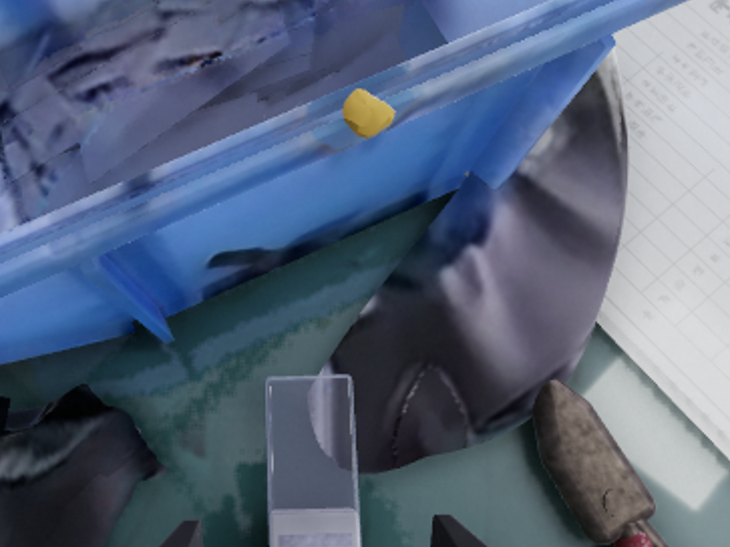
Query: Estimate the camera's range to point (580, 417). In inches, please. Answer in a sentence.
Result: The distance between the lens and point (580, 417) is 6.1 inches.
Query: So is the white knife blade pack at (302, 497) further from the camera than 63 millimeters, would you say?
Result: Yes.
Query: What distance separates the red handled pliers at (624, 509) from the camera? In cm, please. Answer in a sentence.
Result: The red handled pliers at (624, 509) is at a depth of 14.9 centimeters.
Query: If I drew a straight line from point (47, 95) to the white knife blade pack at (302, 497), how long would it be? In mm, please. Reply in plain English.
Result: Straight-line distance, point (47, 95) to the white knife blade pack at (302, 497): 136 millimeters.
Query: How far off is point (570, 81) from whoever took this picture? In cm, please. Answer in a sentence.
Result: The camera sees point (570, 81) at a depth of 12.7 centimeters.
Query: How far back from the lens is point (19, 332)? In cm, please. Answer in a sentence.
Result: In this image, the depth of point (19, 332) is roughly 12.2 centimeters.
